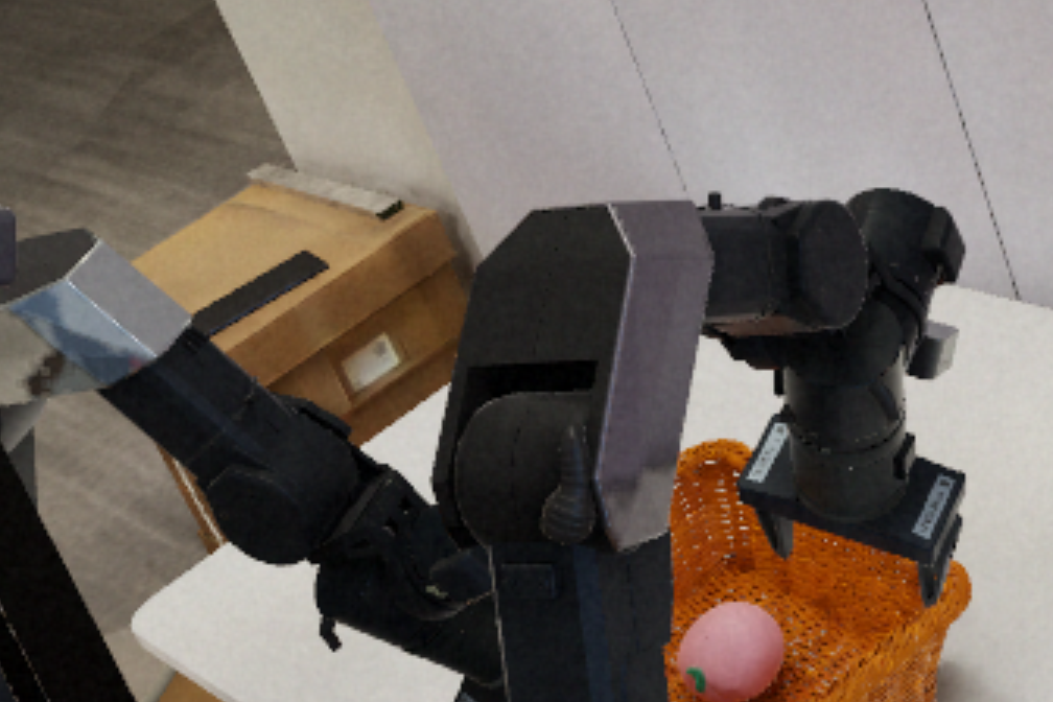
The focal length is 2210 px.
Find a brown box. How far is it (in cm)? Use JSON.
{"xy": [289, 220], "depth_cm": 265.9}
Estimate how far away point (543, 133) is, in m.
2.083
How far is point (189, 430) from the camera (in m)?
1.140
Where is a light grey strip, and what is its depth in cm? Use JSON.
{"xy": [390, 205], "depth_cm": 256.4}
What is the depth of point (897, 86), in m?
1.622
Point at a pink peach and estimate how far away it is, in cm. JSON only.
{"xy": [744, 637], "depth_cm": 130.7}
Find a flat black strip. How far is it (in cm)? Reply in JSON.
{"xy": [239, 302], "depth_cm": 248.2}
